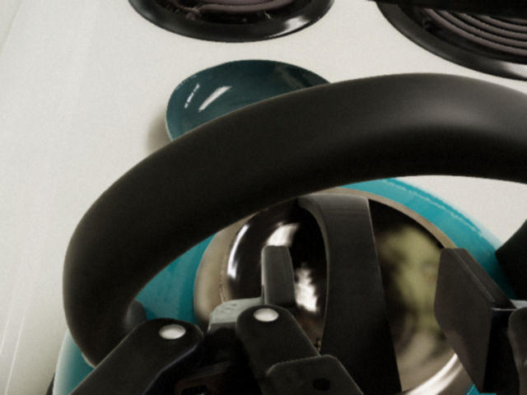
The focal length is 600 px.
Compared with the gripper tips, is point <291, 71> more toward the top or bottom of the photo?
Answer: Top.
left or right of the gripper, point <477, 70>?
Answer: Right.
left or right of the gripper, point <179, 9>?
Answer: Left.
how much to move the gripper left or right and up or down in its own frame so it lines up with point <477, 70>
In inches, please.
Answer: Right 6.0 in; up 0.7 in.
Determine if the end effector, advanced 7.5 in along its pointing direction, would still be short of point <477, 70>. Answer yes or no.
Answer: Yes.
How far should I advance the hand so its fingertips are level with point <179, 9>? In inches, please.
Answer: 15.5 in.
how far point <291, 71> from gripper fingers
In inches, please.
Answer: 11.7 in.
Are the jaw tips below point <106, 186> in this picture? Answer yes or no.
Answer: Yes.
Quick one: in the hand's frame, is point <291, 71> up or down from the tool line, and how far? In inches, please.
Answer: Up 0.9 in.
